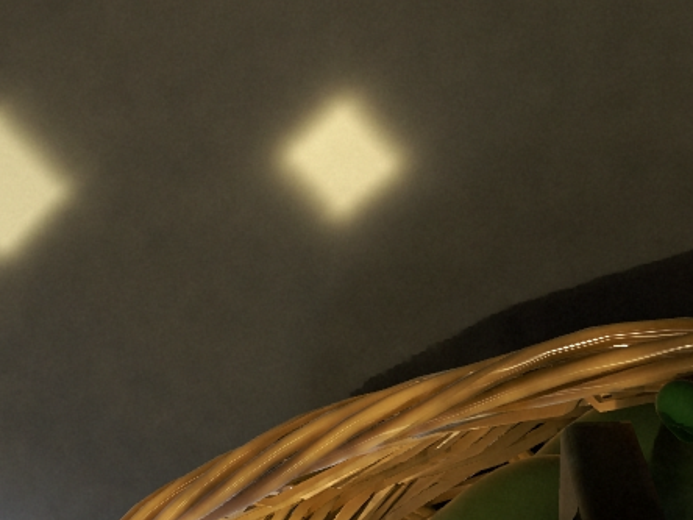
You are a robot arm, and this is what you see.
Am I right that the spot at 567,228 is closer to the camera than the spot at 192,364, or not?
=> Yes.
Guess how far the spot at 170,359 is from the lens. I need it in metres.
=> 0.282
What margin of depth does the spot at 184,330 have over the spot at 567,469 (metres)?
=> 0.120
Need depth of the spot at 167,224 from the camera. I need it in metres.
=> 0.268
distance camera the spot at 439,291
I need it in metres.
=> 0.250
In three-dimensional space, how far apart are the spot at 170,359 and the spot at 567,228 (metres)?
=> 0.086
